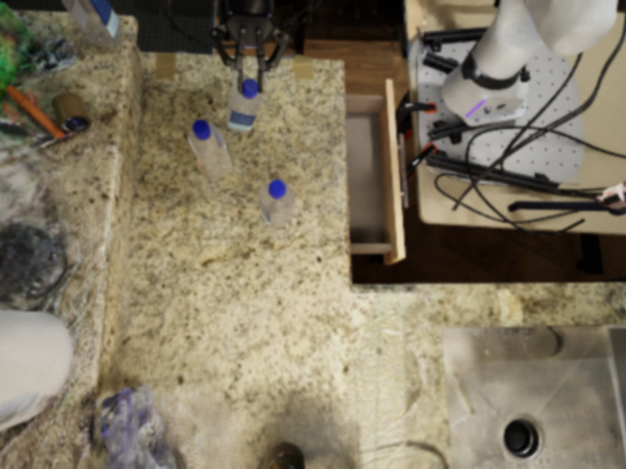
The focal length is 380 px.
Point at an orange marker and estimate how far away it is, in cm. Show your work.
Location: (52, 129)
Opposite edges: (7, 86), (61, 136)
Span in pixels = sqrt((61 - 7)^2 + (136 - 86)^2) = 74 px
Actual span: about 14.4 cm
Distance = focal length * actual span / span in pixels = 380 * 14.4 / 74 = 73.9 cm
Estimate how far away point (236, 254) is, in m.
0.817
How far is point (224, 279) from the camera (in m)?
0.804
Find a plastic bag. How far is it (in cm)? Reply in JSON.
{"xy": [127, 412], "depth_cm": 57.1}
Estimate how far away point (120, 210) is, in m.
0.764
